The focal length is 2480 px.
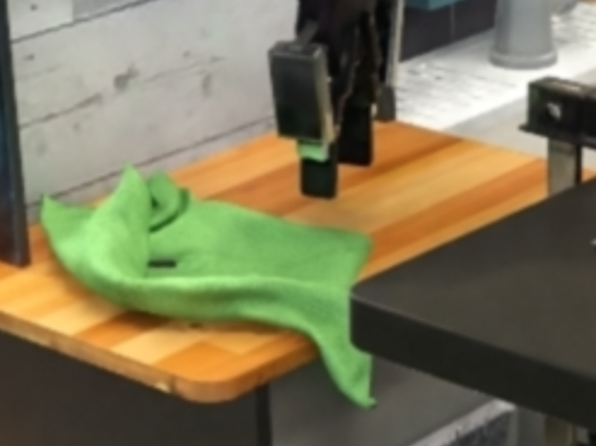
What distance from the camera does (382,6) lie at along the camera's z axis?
1.477 m

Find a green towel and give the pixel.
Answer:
(298, 273)

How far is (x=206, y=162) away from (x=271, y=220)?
6.27 inches

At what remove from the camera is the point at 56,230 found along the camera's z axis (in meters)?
1.470

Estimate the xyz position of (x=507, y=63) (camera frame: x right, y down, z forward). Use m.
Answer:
(0.151, -0.115, 1.792)

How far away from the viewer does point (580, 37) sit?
186.8 centimetres

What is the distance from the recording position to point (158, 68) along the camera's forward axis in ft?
5.172

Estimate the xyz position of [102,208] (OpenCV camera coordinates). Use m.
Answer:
(-0.112, -0.008, 1.425)

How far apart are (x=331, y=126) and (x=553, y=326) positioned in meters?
0.408

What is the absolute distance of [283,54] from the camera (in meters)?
1.383

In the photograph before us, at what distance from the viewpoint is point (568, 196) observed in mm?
1165

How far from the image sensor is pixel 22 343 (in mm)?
1469

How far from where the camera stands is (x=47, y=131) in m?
1.513

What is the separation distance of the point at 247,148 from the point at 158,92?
0.089 meters
